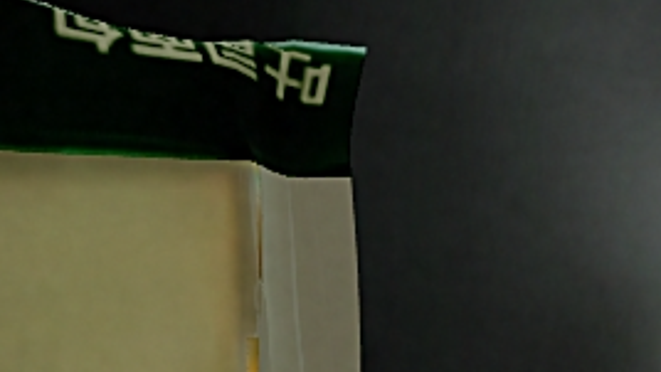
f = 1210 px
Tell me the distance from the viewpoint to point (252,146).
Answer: It's roughly 20.0 cm from the lens.
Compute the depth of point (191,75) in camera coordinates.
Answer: It's 19.3 cm away.
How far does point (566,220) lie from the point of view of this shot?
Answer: That's 44.3 cm.
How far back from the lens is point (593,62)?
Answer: The depth is 45.7 cm.
